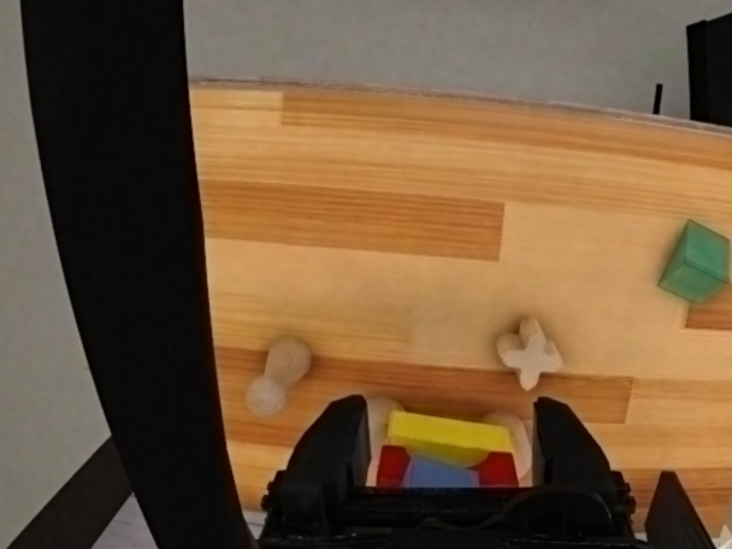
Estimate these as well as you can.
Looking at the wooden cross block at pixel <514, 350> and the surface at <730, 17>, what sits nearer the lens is the wooden cross block at pixel <514, 350>.
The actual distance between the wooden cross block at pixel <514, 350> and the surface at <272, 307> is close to 13.0 cm.
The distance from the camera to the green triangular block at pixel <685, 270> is 28.7 cm.
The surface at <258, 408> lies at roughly 28.3 cm from the camera.
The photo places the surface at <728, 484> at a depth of 33.1 cm.
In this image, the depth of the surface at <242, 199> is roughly 32.2 cm.
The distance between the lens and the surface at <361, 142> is 30.8 cm.
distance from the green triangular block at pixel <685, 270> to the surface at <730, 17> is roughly 51.8 cm
